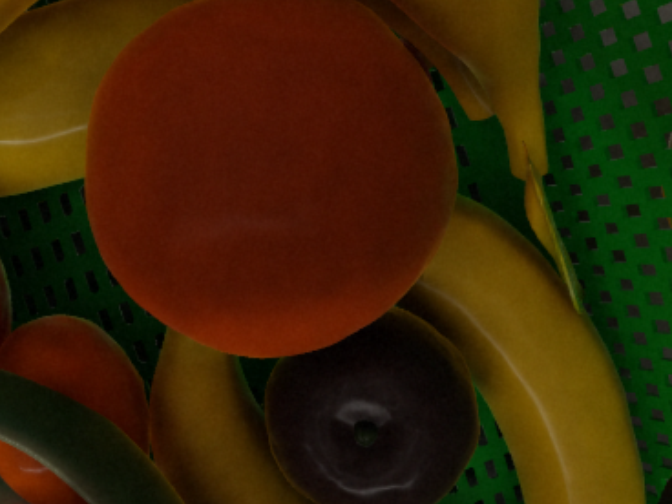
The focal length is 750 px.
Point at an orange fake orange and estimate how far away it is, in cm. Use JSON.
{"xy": [252, 99], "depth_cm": 11.4}
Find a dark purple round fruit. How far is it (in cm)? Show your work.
Position in the image: (400, 409)
Opposite edges: (279, 467), (471, 381)
Span in pixels = √((471 − 279)² + (467 − 381)²) = 210 px
Physical span ≈ 4.9 cm
Distance from the camera = focal length × physical span / span in pixels = 750 × 4.9 / 210 = 17.5 cm
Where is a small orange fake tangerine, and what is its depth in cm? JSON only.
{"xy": [92, 371], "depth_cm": 17.2}
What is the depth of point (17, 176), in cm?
17.3
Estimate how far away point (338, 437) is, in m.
0.17
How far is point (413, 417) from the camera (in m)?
0.16
